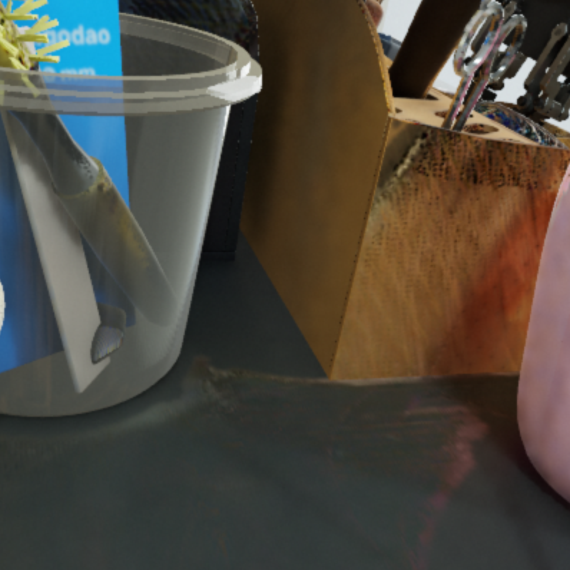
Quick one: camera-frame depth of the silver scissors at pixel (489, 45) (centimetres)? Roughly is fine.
26
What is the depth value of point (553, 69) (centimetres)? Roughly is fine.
45
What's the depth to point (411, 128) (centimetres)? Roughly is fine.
27
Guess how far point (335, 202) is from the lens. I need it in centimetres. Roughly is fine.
31
